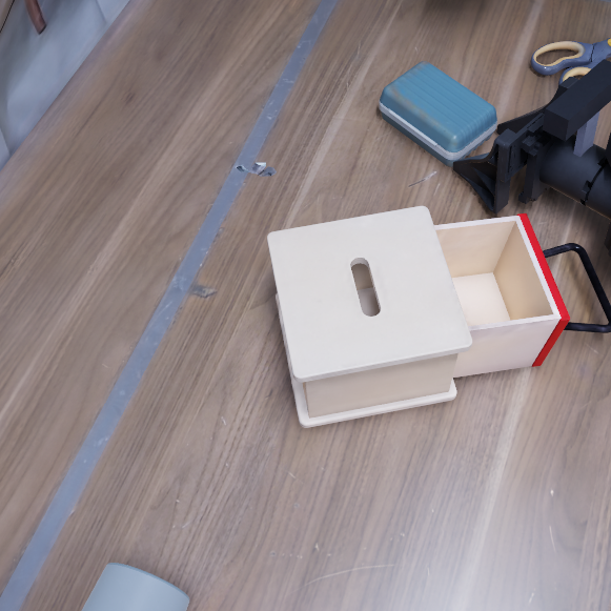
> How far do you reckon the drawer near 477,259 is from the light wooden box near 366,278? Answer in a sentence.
Going straight from the drawer near 477,259 to the light wooden box near 366,278 covers 111 mm.
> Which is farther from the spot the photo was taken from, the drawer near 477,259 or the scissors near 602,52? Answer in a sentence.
Ranking the drawer near 477,259 and the scissors near 602,52 by depth, the farther comes out as the scissors.
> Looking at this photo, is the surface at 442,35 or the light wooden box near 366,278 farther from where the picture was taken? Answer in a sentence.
Of the surface at 442,35 and the light wooden box near 366,278, the more distant from the viewpoint is the surface at 442,35.
